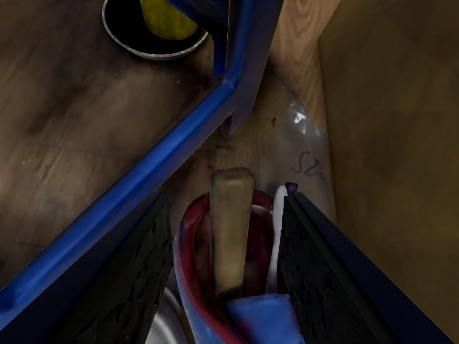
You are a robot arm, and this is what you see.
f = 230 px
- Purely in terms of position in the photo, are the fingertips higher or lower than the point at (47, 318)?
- higher
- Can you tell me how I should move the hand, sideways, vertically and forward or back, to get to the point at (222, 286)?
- 0.1 inches to the left; 2.6 inches down; 2.0 inches forward
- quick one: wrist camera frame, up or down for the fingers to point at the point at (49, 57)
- up
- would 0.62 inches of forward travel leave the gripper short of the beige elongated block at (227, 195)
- yes
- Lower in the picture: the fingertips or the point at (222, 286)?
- the point at (222, 286)
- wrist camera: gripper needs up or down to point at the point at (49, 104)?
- up
